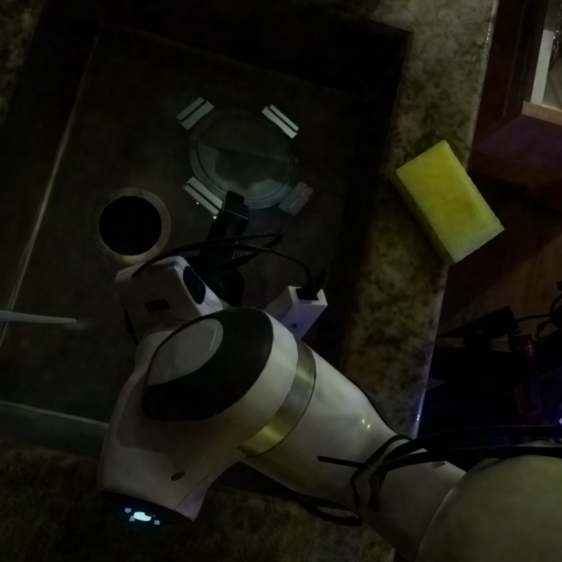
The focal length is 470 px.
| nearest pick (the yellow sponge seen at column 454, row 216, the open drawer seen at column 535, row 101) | the yellow sponge |
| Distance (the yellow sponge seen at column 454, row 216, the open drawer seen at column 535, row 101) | 26.4 cm |
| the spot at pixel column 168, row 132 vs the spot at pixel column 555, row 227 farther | the spot at pixel column 555, row 227 |
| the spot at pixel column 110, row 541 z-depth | 43.6 cm |
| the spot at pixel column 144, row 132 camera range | 64.1 cm |
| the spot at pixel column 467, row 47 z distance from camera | 53.2 cm |
